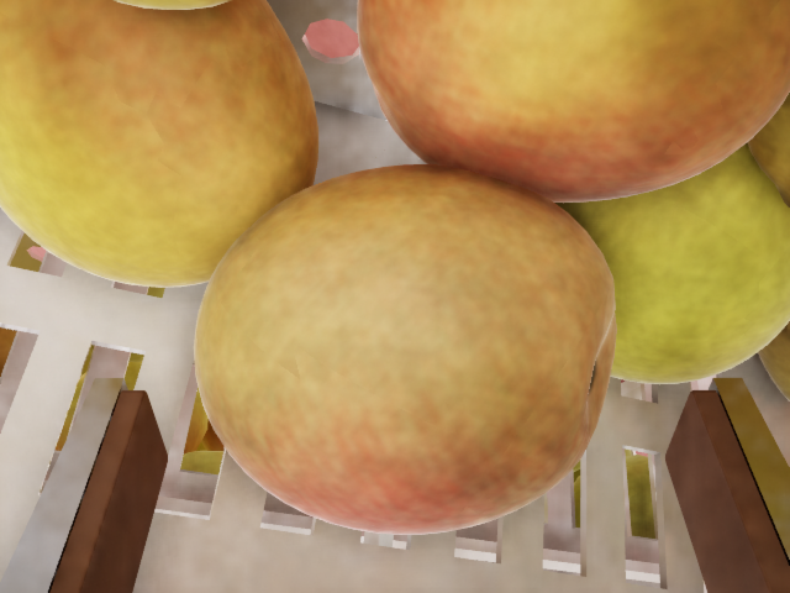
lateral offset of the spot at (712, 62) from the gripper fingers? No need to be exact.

3 cm to the right.

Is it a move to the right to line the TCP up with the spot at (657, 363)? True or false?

True.

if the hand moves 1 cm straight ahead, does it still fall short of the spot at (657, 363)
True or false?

True.

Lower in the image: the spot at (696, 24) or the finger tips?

The finger tips.

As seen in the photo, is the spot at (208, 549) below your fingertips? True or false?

True.

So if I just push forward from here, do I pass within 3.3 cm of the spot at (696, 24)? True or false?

False.

